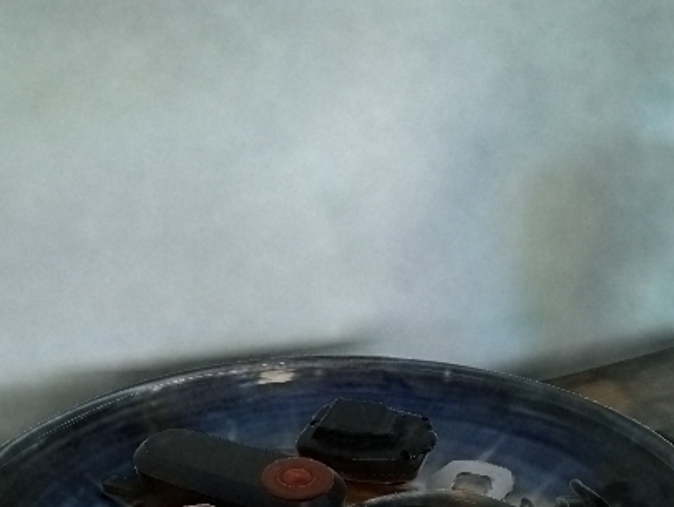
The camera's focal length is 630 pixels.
The real-world distance between the point at (301, 15) and the point at (387, 223) is approximately one hundred twenty-six millimetres.
Measured point to point, the point at (307, 42) and the point at (628, 191) are two hundred fifty-one millimetres apart.
The camera sees the point at (387, 223) at a depth of three hundred sixty millimetres.
